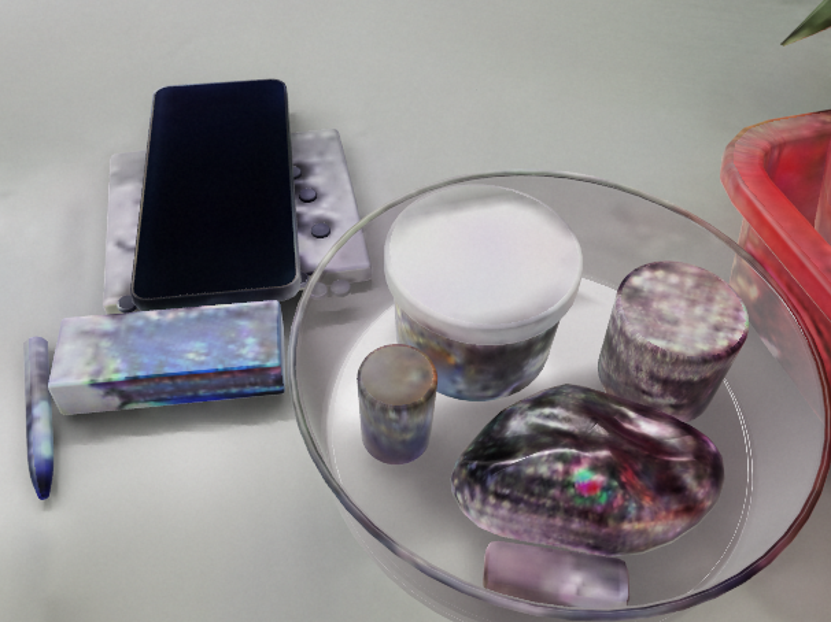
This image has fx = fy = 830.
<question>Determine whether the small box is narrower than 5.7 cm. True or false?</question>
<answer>True.</answer>
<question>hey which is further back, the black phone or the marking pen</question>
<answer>the black phone</answer>
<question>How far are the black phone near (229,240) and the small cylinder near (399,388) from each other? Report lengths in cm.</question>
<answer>Roughly 13.0 cm in a straight line.</answer>
